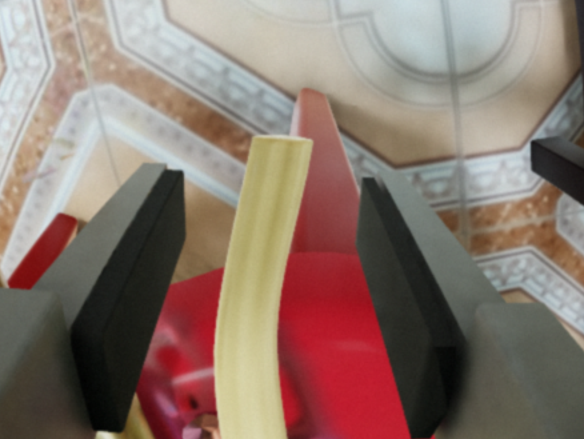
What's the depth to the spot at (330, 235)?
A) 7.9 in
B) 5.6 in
A
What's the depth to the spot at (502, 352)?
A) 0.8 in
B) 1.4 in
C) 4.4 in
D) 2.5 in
B
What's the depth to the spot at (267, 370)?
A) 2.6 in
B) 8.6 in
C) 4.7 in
C
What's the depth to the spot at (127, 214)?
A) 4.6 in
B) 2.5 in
B
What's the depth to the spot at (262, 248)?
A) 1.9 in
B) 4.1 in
B
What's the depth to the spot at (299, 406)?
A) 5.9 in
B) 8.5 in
A
